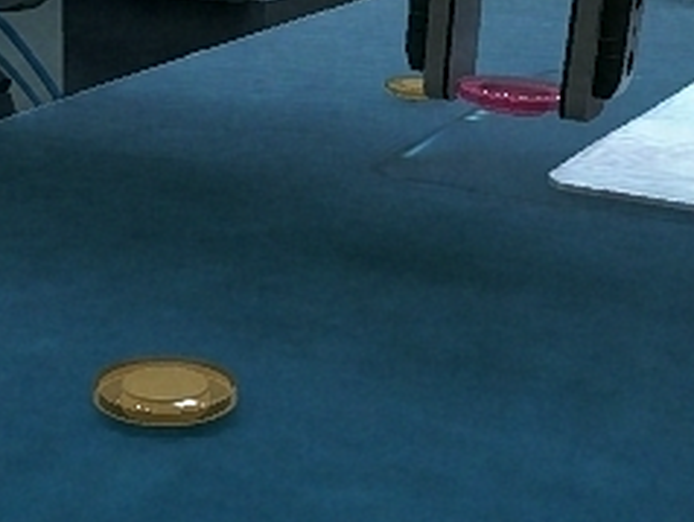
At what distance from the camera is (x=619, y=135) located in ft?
1.855

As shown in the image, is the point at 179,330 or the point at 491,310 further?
the point at 491,310

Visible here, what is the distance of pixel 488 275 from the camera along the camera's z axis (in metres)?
0.413

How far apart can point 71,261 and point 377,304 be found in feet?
0.276

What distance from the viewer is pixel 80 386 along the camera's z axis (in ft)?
1.074

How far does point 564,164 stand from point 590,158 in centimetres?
1.4

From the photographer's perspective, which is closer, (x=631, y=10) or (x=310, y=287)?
(x=631, y=10)

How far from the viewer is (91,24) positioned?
3.094 ft

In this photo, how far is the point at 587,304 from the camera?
39.5 cm

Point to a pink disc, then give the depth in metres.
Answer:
[540,100], 0.380 metres

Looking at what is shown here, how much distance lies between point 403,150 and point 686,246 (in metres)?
0.128

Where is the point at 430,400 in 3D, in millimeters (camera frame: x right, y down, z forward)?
(17, 29, 330)

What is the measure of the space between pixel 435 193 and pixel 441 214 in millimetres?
23

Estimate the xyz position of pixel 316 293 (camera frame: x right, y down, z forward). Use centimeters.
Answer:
(-0.8, 0.8, 39.3)

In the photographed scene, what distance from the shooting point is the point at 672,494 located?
0.962 ft

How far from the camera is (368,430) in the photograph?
1.029 feet

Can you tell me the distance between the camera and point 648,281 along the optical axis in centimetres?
41.5
